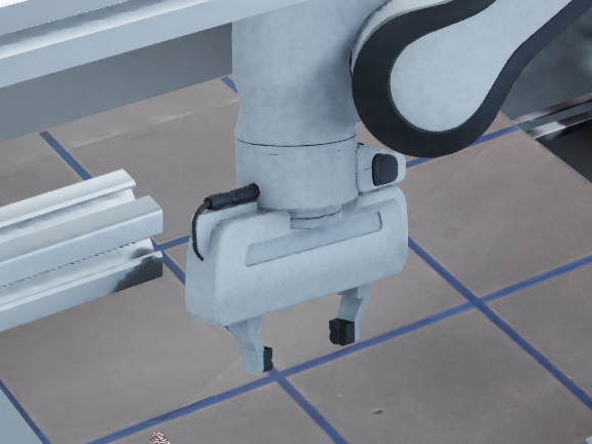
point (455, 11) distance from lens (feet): 4.4
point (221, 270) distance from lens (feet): 4.6
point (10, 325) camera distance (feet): 2.3
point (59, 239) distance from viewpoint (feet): 2.2
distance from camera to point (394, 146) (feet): 4.5
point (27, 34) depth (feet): 2.1
